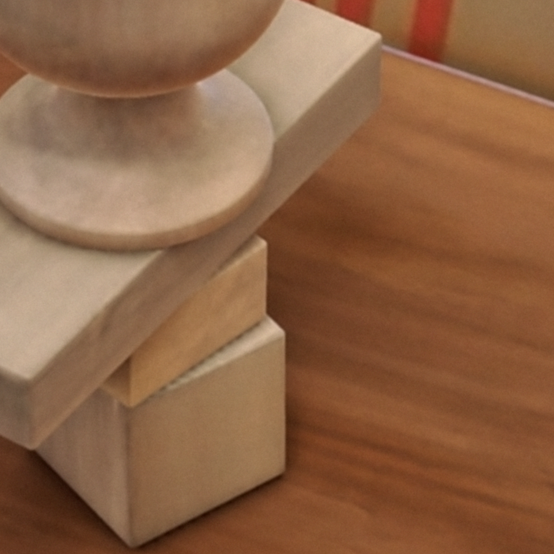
- the wooden cup at <127, 17> distance from the spot at <38, 134>: 1.7 inches.
- closer to viewer the wooden cup at <127, 17> vs the spot at <476, 348>: The wooden cup at <127, 17>.
- distance between the spot at <254, 516> and the spot at <312, 9>: 3.0 inches.
- dist the spot at <537, 311> to the spot at <244, 490>: 2.5 inches.
- direct distance the spot at <476, 348>–the spot at <106, 164>: 3.8 inches.
